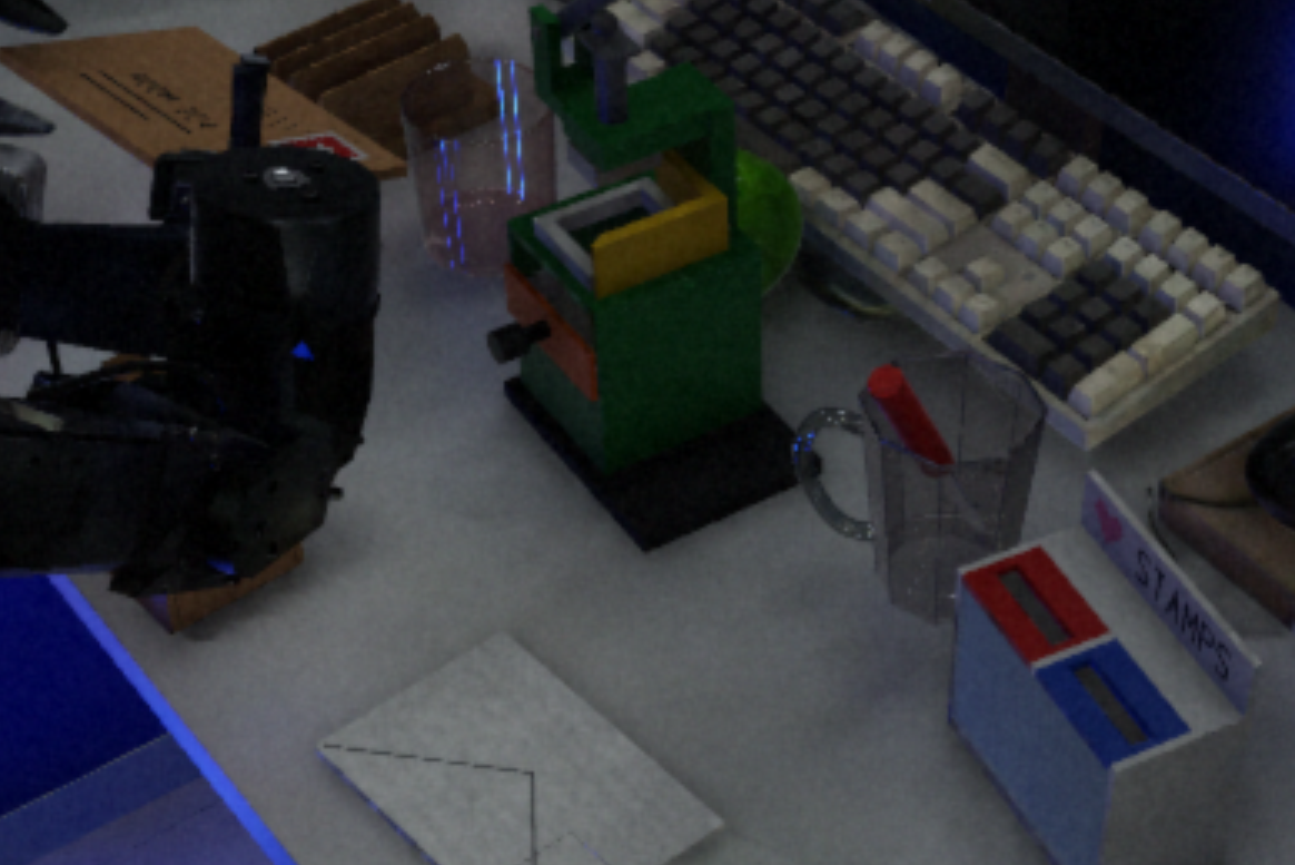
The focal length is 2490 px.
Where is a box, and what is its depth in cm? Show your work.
Location: (1143, 706)
Endpoints: (999, 555), (1224, 857)
Size in the image = √((1224 − 999)² + (857 − 555)²) = 377 px
True size ≈ 15.6 cm
Depth = focal length × true size ÷ size in the image = 2490 × 15.6 ÷ 377 = 103.0 cm
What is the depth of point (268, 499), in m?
0.810
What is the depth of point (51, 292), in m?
0.904
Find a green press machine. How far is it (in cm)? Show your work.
Location: (649, 332)
Endpoints: (508, 253), (737, 214)
Size in the image = √((737 − 508)² + (253 − 214)²) = 232 px
True size ≈ 11.0 cm
Depth = focal length × true size ÷ size in the image = 2490 × 11.0 ÷ 232 = 118.1 cm
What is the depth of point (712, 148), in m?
1.132
